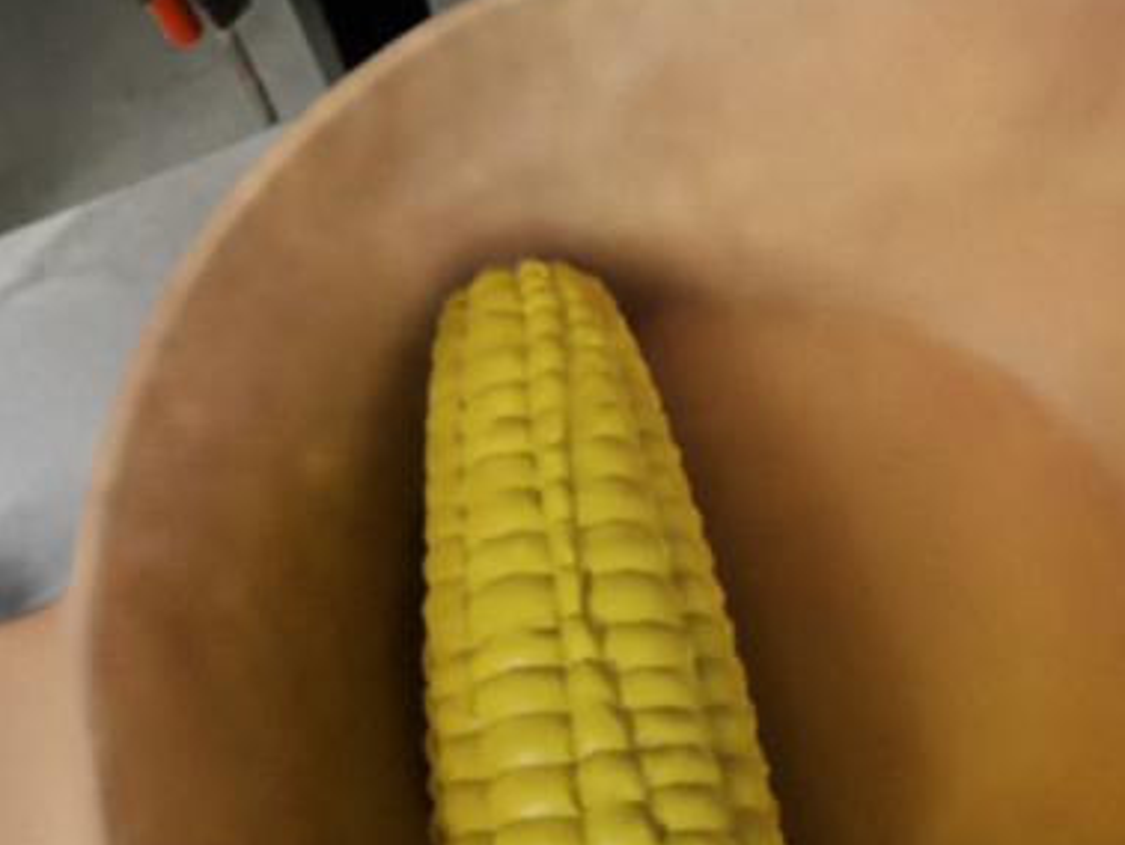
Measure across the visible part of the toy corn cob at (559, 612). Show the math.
True span ~ 2.8 cm
Edge pixels: (425, 627), (722, 594)
Apparent span = sqrt((722 - 425)**2 + (627 - 594)**2) = 299 px
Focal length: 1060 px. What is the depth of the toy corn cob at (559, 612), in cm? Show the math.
Distance = focal length * true span / apparent span = 1060 * 2.8 / 299 = 9.9 cm
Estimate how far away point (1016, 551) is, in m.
0.117
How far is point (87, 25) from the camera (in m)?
1.451
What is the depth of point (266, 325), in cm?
10.6
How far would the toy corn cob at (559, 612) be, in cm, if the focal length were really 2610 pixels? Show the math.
Distance = focal length * true span / apparent span = 2610 * 2.8 / 299 = 24.4 cm
